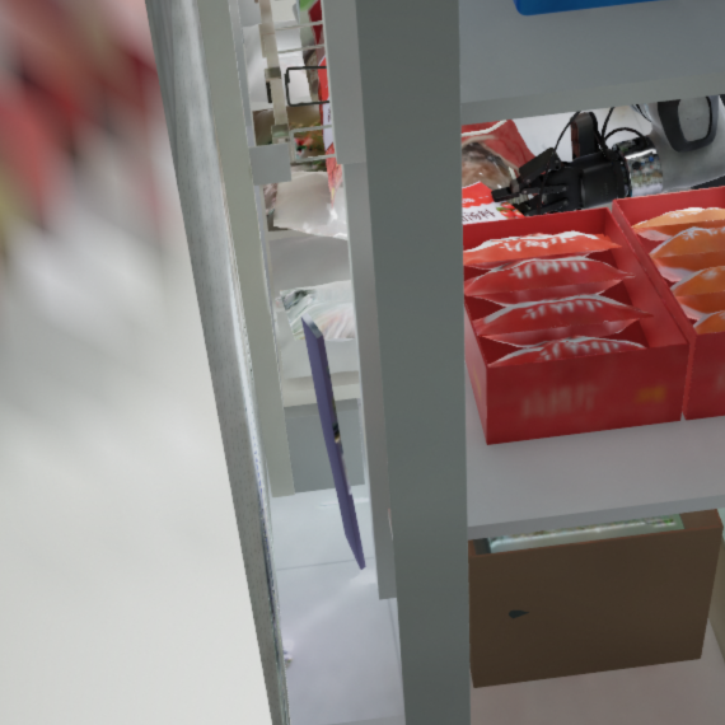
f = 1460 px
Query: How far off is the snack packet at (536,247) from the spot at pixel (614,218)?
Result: 0.4 ft
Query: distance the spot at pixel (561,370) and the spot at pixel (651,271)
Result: 0.6 ft
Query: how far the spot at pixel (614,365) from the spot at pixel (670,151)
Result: 2.8 ft
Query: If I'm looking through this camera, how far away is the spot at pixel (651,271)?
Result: 4.6 ft
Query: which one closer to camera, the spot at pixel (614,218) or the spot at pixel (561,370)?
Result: the spot at pixel (561,370)
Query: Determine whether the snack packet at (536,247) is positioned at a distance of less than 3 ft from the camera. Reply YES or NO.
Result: NO
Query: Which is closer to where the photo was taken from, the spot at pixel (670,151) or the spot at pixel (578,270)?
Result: the spot at pixel (578,270)
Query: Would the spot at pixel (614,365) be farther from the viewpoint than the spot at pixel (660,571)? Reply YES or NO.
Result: NO
